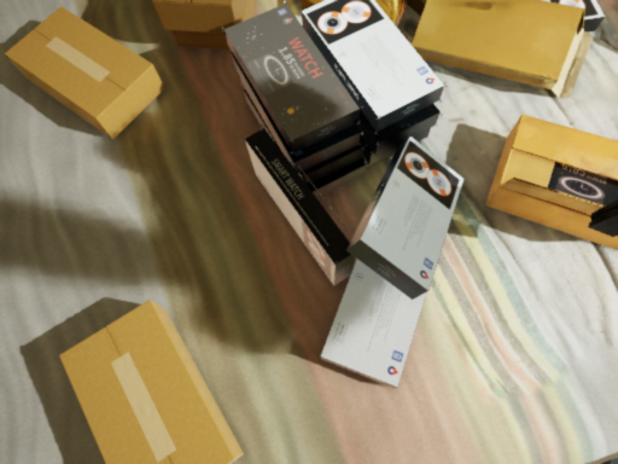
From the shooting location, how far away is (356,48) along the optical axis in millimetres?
583

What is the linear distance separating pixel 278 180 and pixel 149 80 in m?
0.29

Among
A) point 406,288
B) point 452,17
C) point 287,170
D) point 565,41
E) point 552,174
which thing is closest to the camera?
point 406,288

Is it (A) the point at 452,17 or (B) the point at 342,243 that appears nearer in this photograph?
(B) the point at 342,243

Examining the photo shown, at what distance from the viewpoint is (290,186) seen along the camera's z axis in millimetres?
537

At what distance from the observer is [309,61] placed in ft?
1.90

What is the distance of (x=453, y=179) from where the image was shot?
1.960 feet

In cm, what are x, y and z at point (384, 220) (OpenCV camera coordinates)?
(8.5, -1.3, 50.6)

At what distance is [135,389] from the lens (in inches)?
19.58

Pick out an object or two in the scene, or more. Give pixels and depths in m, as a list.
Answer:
- sealed brown cardboard box (126, 418): 0.487 m
- watch box (310, 209): 0.526 m
- open cardboard box (525, 154): 0.588 m

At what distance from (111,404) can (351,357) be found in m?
0.27

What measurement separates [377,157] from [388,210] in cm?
12.0

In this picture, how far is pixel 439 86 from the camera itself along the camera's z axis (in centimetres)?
55.7

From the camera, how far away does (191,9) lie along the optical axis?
2.106ft

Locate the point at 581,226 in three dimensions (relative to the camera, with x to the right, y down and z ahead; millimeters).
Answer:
(347, -7, 575)

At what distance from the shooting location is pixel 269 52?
58.7 cm

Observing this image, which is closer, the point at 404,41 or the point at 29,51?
the point at 404,41

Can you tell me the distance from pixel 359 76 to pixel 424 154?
13.1 cm
